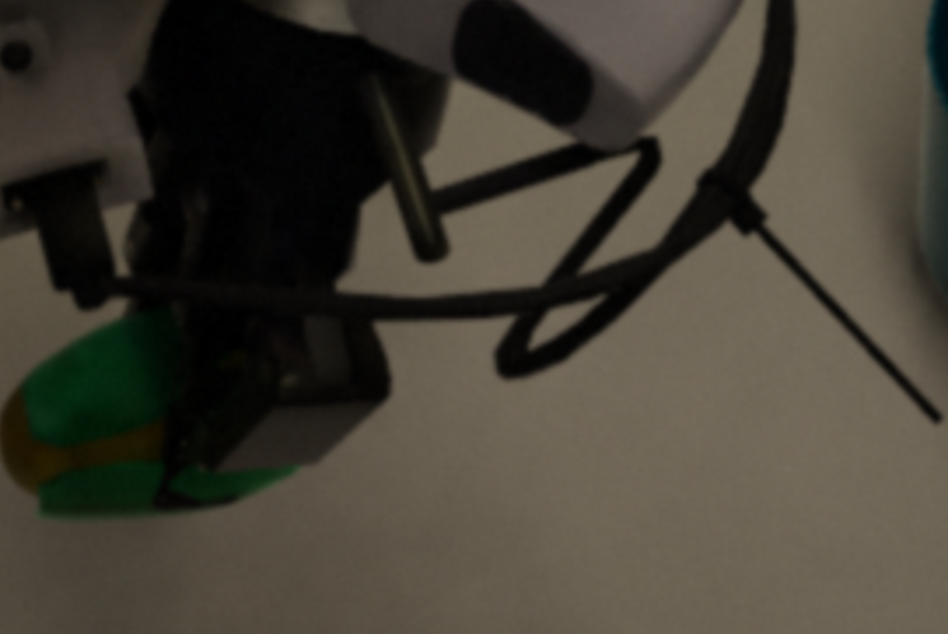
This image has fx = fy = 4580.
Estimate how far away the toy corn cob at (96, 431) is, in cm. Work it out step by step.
Physical size: about 4.6 cm
Edges: (80, 336), (112, 521)
Apparent size = sqrt((112 - 80)^2 + (521 - 336)^2) = 188 px
Distance = focal length * physical size / apparent size = 4580 * 4.6 / 188 = 112.1 cm
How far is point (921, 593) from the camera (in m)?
1.205
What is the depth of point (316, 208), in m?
1.010
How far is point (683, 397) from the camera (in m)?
1.240
